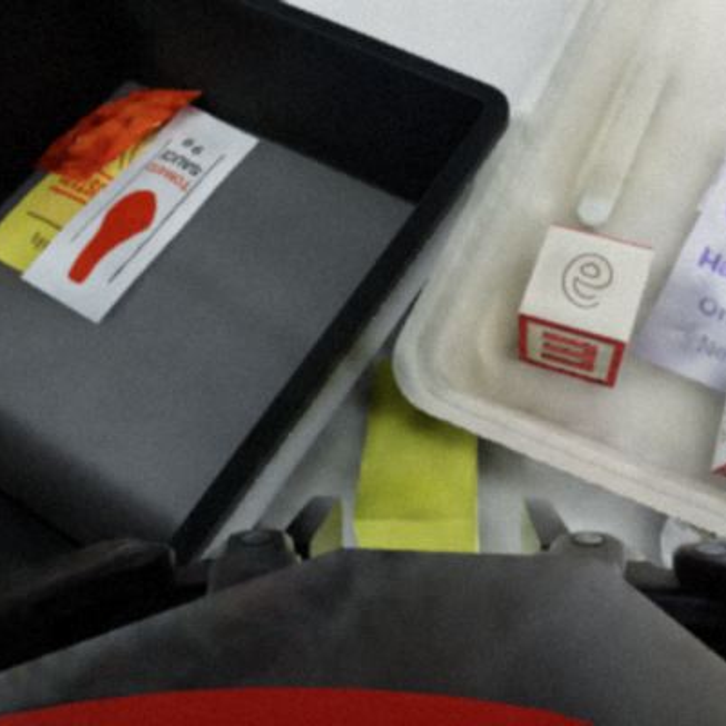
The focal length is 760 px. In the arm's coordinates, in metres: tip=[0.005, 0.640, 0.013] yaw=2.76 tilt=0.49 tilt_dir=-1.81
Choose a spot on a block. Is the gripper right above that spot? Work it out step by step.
Block: pixel (588, 342)
Spot straight below the gripper: (439, 562)
Error right in the picture ≈ 0.041 m
Error up in the picture ≈ 0.054 m
Picture right, in the arm's axes = (cos(yaw), sin(yaw)) = (cos(2.76), sin(2.76)) = (-0.928, 0.372)
Picture up, in the arm's axes = (-sin(yaw), cos(yaw)) = (-0.372, -0.928)
Move = error right × picture right + error up × picture up = 0.041 × (-0.928, 0.372) + 0.054 × (-0.372, -0.928) = (-0.058, -0.035) m
New position = tip + move = (0.005, 0.640) + (-0.058, -0.035) = (-0.053, 0.605) m
Length of the move = √((-0.058)² + (-0.035)²) = 0.068 m
Lined up (within 0.02 m)? 0.068 ≥ 0.02, so no
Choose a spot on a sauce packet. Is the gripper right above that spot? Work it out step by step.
Sauce packet: pixel (166, 206)
Spot straight below the gripper: (439, 562)
Error right in the picture ≈ -0.092 m
Error up in the picture ≈ 0.120 m
Picture right, in the arm's axes = (cos(yaw), sin(yaw)) = (cos(2.76), sin(2.76)) = (-0.928, 0.372)
Picture up, in the arm's axes = (-sin(yaw), cos(yaw)) = (-0.372, -0.928)
Move = error right × picture right + error up × picture up = -0.092 × (-0.928, 0.372) + 0.120 × (-0.372, -0.928) = (0.041, -0.146) m
New position = tip + move = (0.005, 0.640) + (0.041, -0.146) = (0.046, 0.494) m
Length of the move = √(0.041² + (-0.146)²) = 0.152 m
Lined up (within 0.02 m)? 0.152 ≥ 0.02, so no
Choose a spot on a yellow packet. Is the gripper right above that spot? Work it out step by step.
Yellow packet: pixel (49, 200)
Spot straight below the gripper: (439, 562)
Error right in the picture ≈ -0.133 m
Error up in the picture ≈ 0.123 m
Picture right, in the arm's axes = (cos(yaw), sin(yaw)) = (cos(2.76), sin(2.76)) = (-0.928, 0.372)
Picture up, in the arm's axes = (-sin(yaw), cos(yaw)) = (-0.372, -0.928)
Move = error right × picture right + error up × picture up = -0.133 × (-0.928, 0.372) + 0.123 × (-0.372, -0.928) = (0.078, -0.164) m
New position = tip + move = (0.005, 0.640) + (0.078, -0.164) = (0.083, 0.476) m
Length of the move = √(0.078² + (-0.164)²) = 0.182 m
Lined up (within 0.02 m)? 0.182 ≥ 0.02, so no
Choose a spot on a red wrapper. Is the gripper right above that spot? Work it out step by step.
Red wrapper: pixel (82, 156)
Spot straight below the gripper: (439, 562)
Error right in the picture ≈ -0.124 m
Error up in the picture ≈ 0.140 m
Picture right, in the arm's axes = (cos(yaw), sin(yaw)) = (cos(2.76), sin(2.76)) = (-0.928, 0.372)
Picture up, in the arm's axes = (-sin(yaw), cos(yaw)) = (-0.372, -0.928)
Move = error right × picture right + error up × picture up = -0.124 × (-0.928, 0.372) + 0.140 × (-0.372, -0.928) = (0.063, -0.176) m
New position = tip + move = (0.005, 0.640) + (0.063, -0.176) = (0.068, 0.464) m
Length of the move = √(0.063² + (-0.176)²) = 0.187 m
Lined up (within 0.02 m)? 0.187 ≥ 0.02, so no
